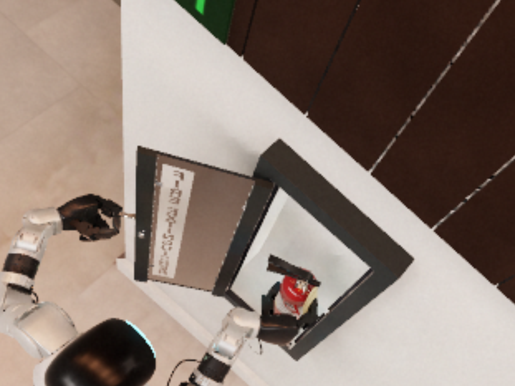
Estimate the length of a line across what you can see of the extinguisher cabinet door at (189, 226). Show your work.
Real size ≈ 21.7 cm
Edges: (135, 212), (248, 243)
Size in pixels = √((248 - 135)² + (243 - 212)²) = 117 px
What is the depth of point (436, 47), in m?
0.653
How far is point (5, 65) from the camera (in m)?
2.270
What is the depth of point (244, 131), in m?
1.035
